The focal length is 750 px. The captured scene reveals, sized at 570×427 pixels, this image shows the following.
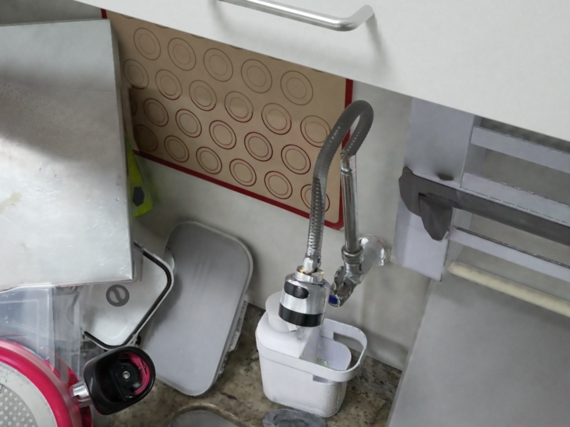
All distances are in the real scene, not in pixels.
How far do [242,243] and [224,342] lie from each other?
0.160m

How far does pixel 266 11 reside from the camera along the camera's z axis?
45.8cm

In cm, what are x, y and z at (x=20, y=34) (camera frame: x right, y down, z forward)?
(-37.2, -25.2, 106.2)

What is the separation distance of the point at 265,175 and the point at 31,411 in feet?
1.442

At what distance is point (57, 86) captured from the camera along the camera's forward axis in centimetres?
106.5

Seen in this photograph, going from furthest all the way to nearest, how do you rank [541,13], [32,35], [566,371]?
[32,35] > [566,371] > [541,13]

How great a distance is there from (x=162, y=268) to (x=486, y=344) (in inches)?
19.85

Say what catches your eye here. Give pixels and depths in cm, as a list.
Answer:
- clear plastic container [23, 324]: 103.7 cm
- white wall rack [442, 199]: 82.4 cm
- chrome flexible tap spout [299, 308]: 77.4 cm

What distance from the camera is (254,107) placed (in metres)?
1.013

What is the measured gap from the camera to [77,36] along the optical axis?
1.065 m

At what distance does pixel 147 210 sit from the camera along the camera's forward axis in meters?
1.191

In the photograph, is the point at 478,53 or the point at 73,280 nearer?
the point at 478,53

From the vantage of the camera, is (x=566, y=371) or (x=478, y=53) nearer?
(x=478, y=53)

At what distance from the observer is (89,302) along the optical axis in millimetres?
1190

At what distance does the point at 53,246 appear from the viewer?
1067 millimetres

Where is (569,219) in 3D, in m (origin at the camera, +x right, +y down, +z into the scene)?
(0.285, 0.006, 0.754)

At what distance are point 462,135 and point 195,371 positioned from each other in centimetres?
64.0

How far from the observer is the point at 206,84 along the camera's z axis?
40.81 inches
